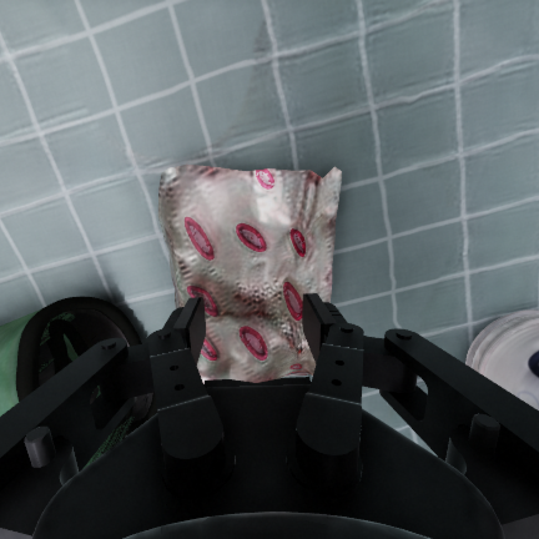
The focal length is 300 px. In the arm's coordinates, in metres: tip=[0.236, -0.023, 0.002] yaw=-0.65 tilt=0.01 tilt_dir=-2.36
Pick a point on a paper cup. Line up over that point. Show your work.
Paper cup: at (507, 327)
Where the gripper would land: (252, 294)
Error right in the picture ~ 0.170 m
Error up in the picture ~ -0.035 m
Picture right, in the arm's axes = (cos(yaw), sin(yaw)) = (cos(-0.65), sin(-0.65)) = (0.796, -0.605)
Picture up, in the arm's axes = (-sin(yaw), cos(yaw)) = (0.605, 0.796)
Move = error right * picture right + error up * picture up = 0.170 * (0.796, -0.605) + (-0.035) * (0.605, 0.796) = (0.114, -0.131) m
Target = tip + move = (0.236, -0.023) + (0.114, -0.131) = (0.350, -0.154) m
Distance to move = sqrt(0.114**2 + (-0.131)**2) = 0.174 m
Already lined up (within 0.02 m)? 0.174 >= 0.02, so no
